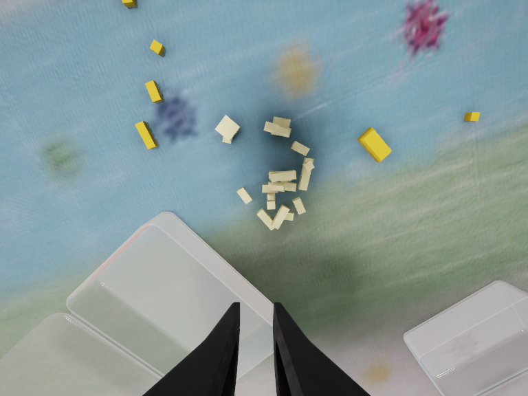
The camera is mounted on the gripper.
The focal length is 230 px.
> Which way, and how far, should the hand shift sideways to be centered on the cream block at (277, 175)?
1.0 centimetres right
> So is the yellow block at (370, 144) left of the fingers, or right of them?
right
> Calculate the gripper-frame translation, excluding approach, that aligns the gripper with the spot at pixel (36, 200).
11.2 centimetres left and 4.7 centimetres up
> How far do I shift left or right to line up with the spot at pixel (348, 64)?
4.3 centimetres right
